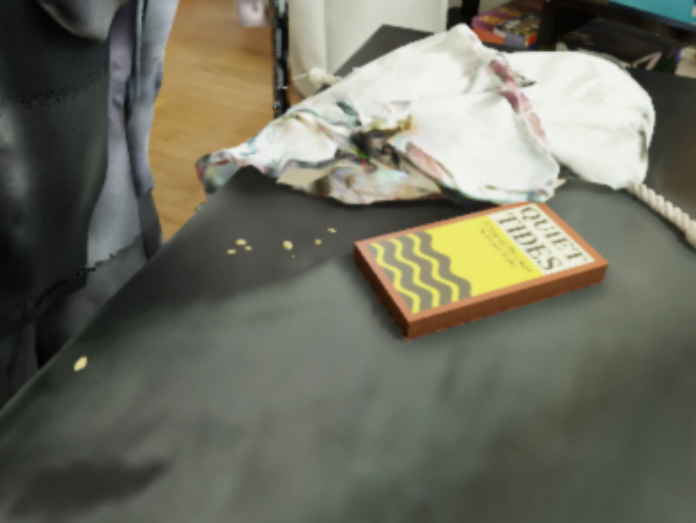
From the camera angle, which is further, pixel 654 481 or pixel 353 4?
pixel 353 4

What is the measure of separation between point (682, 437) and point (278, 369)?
0.913ft

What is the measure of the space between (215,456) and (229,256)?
20.5 centimetres

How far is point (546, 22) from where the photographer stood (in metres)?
1.77

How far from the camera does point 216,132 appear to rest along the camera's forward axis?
170.2 centimetres

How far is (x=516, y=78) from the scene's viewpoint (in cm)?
73.7

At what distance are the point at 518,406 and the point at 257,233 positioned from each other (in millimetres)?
276

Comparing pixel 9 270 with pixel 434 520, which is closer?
pixel 434 520

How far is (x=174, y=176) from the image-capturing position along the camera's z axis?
1.54 metres

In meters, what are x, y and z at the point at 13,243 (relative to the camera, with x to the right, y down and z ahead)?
(-0.289, -0.015, 0.609)

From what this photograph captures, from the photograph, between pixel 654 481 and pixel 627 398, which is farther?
pixel 627 398

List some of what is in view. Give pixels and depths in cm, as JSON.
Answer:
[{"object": "rope", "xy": [695, 233], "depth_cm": 62.3}, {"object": "white cloth", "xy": [340, 144], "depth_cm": 66.3}]

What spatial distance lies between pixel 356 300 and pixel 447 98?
0.785 ft

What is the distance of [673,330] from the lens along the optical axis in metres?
0.55

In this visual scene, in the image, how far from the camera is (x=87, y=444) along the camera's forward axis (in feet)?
1.49

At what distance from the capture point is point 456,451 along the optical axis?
0.46 m

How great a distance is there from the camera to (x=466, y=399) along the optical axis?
19.32 inches

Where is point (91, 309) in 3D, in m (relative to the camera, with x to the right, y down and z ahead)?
(-0.276, 0.052, 0.756)
